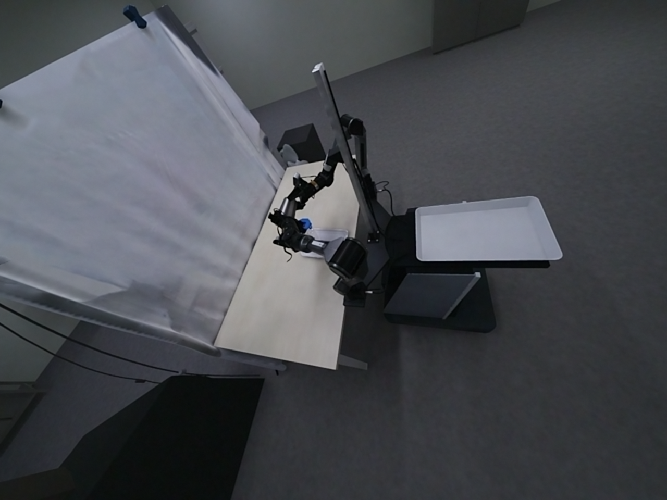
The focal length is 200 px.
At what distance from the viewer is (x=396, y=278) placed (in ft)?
3.86

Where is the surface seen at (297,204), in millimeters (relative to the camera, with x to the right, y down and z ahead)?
(-171, -218, 980)

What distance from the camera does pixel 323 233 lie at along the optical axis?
1211mm

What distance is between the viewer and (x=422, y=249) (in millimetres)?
922

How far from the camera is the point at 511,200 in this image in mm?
867

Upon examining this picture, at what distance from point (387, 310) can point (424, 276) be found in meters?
0.61

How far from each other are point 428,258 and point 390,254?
0.543ft

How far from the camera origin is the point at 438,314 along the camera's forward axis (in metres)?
1.27

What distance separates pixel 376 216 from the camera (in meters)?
1.09

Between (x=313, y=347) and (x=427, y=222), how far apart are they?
2.573ft

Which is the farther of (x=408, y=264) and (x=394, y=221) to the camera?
(x=394, y=221)

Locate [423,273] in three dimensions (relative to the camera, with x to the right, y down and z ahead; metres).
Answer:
(0.391, 0.103, 0.885)

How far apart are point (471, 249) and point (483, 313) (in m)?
0.66

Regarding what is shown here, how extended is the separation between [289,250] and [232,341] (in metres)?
0.56

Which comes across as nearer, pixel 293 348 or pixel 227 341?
pixel 293 348

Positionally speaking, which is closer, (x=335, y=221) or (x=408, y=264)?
(x=408, y=264)

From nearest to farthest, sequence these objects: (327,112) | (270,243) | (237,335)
(327,112)
(237,335)
(270,243)

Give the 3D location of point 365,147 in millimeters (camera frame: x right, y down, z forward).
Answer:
(148, -484, 963)

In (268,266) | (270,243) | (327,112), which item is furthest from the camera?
(270,243)

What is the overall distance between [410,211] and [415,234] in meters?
0.17

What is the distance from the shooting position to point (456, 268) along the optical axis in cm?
84.8

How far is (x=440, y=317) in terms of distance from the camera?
1.31 metres

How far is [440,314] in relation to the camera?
1.27m
